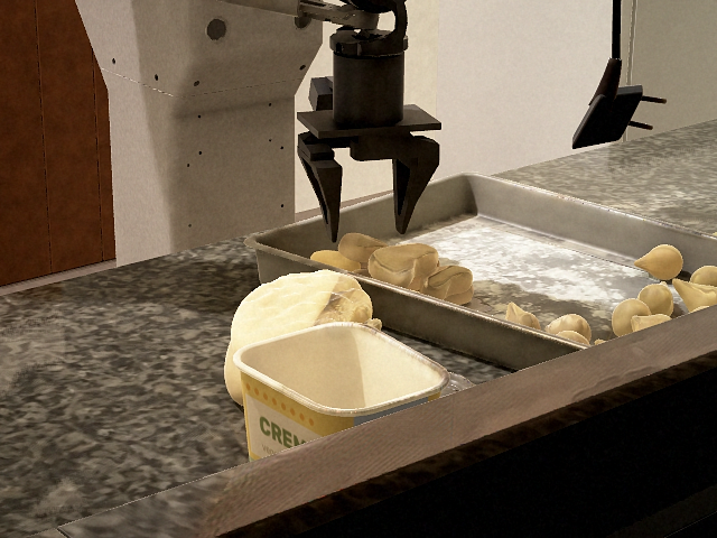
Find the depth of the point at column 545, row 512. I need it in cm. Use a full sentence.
As far as I can tell, the point at column 545, row 512 is 86 centimeters from the camera.
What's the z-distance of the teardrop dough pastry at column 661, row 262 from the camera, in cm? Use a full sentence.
The teardrop dough pastry at column 661, row 262 lies at roughly 129 centimeters from the camera.
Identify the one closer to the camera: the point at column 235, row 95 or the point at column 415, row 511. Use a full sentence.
Out of the point at column 235, row 95 and the point at column 415, row 511, closest to the camera is the point at column 415, row 511.
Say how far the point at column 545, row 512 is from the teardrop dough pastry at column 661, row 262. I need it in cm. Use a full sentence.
The segment joining the point at column 545, row 512 and the teardrop dough pastry at column 661, row 262 has a length of 48 centimeters.
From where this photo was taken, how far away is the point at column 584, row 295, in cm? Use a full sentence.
Seen from the camera, the point at column 584, row 295 lies at a depth of 127 centimeters.
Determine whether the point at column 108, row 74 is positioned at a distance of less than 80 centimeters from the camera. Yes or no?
No
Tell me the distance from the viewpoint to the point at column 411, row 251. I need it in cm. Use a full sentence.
Seen from the camera, the point at column 411, row 251 lies at a depth of 123 centimeters.
